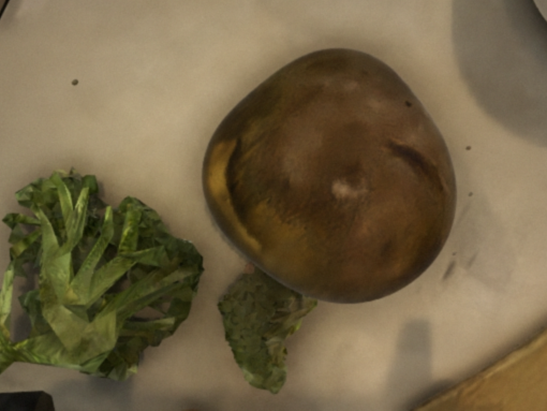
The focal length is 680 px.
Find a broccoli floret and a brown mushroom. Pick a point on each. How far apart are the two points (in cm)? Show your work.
Broccoli floret: pixel (91, 325), depth ≈ 16.4 cm
Brown mushroom: pixel (300, 184), depth ≈ 14.6 cm
Gap across the image ≈ 6.1 cm
Depth gap = 16.4 - 14.6 = 1.8 cm
Straight-line distance = √(gap across the image² + depth gap²) = √(6.1² + 1.8²) = 6.4 cm
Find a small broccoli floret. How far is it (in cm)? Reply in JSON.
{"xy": [251, 320], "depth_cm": 17.4}
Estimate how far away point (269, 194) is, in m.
0.149
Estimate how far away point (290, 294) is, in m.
0.176
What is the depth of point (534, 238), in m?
0.192
